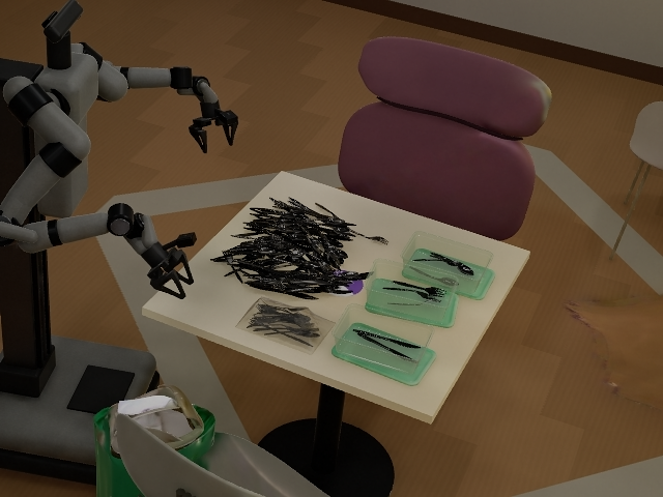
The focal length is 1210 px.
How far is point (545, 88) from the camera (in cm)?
366.5
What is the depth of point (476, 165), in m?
3.90
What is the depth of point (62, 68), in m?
3.00
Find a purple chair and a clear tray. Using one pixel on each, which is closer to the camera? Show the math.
Purple chair: at (386, 155), depth ≈ 398.7 cm
Clear tray: at (422, 251), depth ≈ 341.1 cm
Depths: 341.1 < 398.7
Closer: clear tray
